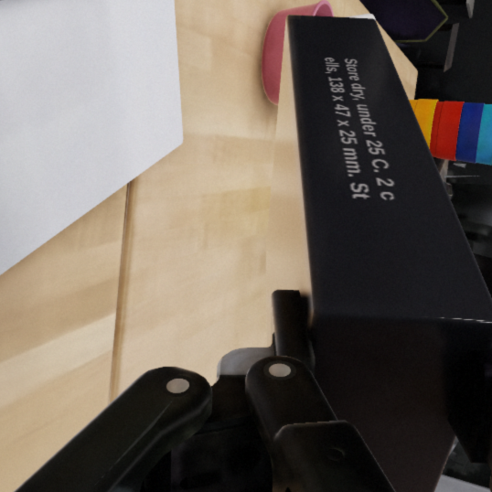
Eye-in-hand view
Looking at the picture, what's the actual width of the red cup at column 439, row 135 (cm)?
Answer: 3.6 cm
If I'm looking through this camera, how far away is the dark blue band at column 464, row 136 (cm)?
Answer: 90.5 cm
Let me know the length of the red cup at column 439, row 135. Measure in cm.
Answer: 8.4 cm
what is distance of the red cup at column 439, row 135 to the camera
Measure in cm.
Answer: 91.8 cm
